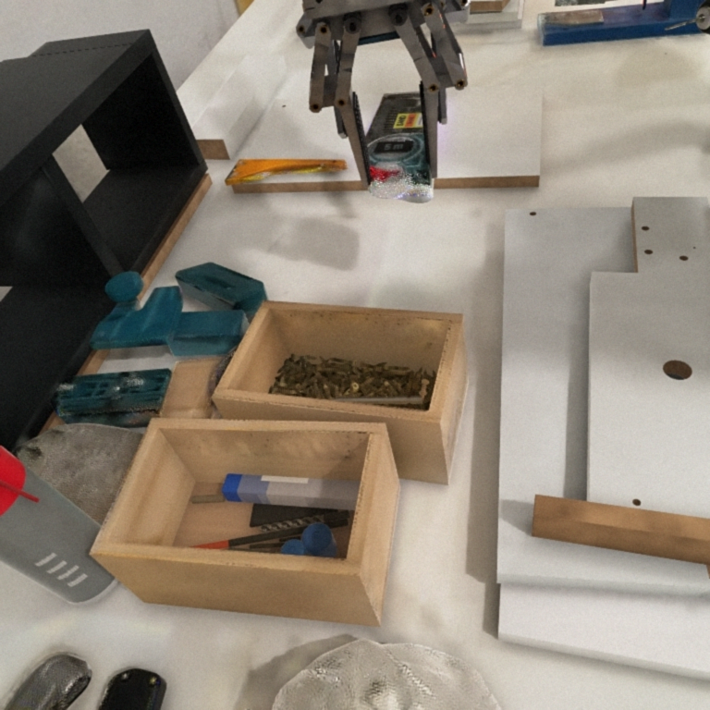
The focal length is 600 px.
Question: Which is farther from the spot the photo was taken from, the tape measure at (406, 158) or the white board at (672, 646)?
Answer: The tape measure

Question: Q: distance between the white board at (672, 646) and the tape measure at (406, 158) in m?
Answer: 0.38 m

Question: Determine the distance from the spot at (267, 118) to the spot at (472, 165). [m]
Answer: 0.35 m

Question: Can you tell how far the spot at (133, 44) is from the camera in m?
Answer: 0.66 m

